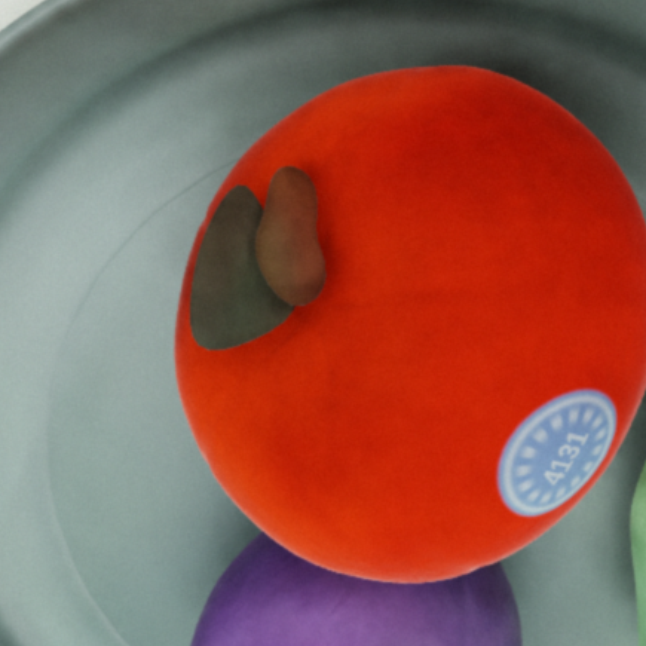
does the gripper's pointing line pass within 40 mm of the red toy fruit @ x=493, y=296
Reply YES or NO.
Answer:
YES.
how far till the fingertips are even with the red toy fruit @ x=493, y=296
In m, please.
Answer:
0.022 m.
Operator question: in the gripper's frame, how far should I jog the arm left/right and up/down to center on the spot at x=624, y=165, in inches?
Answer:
Right: 2.0 in, then up: 1.1 in.
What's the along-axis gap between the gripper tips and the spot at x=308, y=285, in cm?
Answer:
3.0 cm.
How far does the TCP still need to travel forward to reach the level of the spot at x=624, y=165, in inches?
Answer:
3.8 in.
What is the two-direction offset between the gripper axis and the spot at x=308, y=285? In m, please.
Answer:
Left: 0.009 m, then up: 0.022 m.
